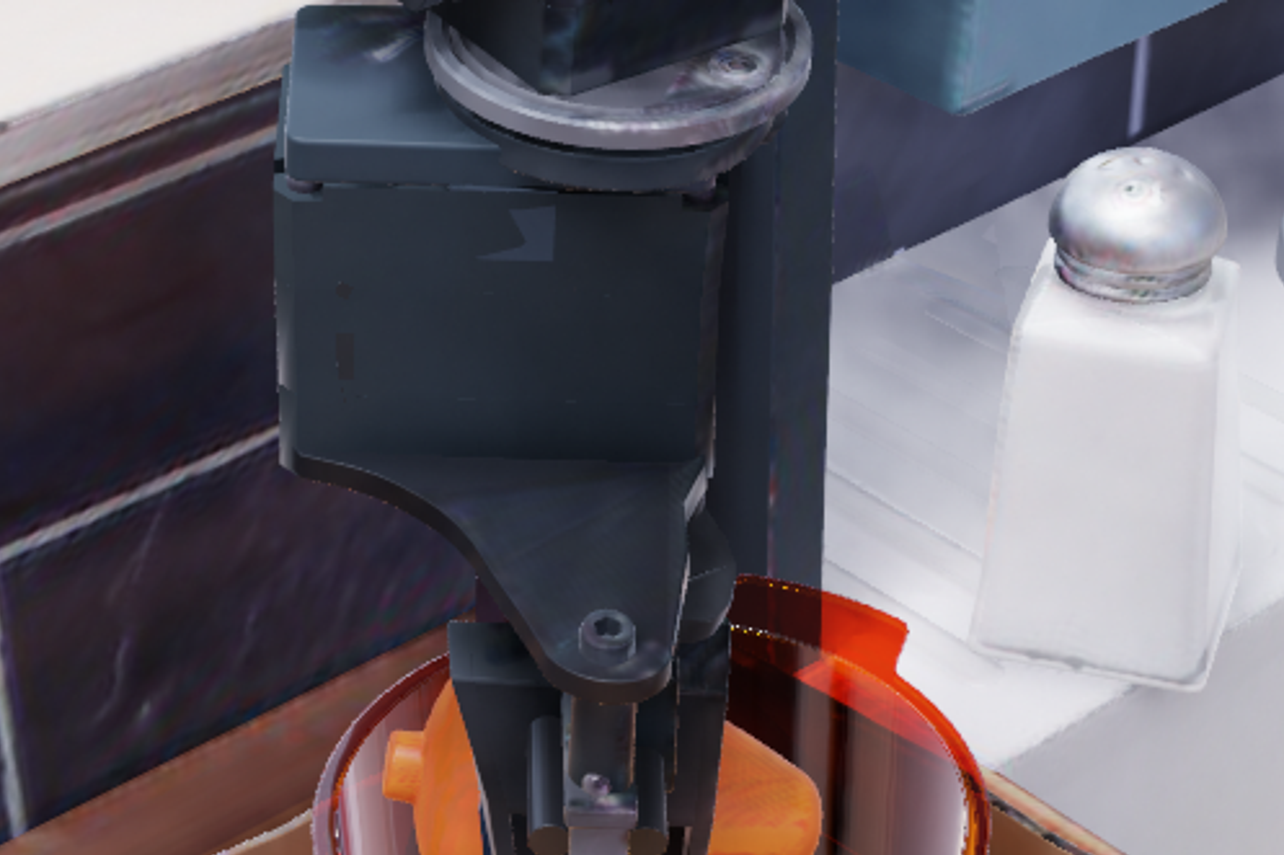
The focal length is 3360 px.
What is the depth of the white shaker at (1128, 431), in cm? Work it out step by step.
Physical span ≈ 8.1 cm
Endpoints: (1093, 676), (1169, 152)
Span in pixels = √((1169 - 1093)² + (676 - 152)²) = 529 px
Depth = focal length × physical span / span in pixels = 3360 × 8.1 / 529 = 51.4 cm
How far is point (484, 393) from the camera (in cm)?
35.2
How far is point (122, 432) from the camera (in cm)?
46.4
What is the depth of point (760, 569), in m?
0.496
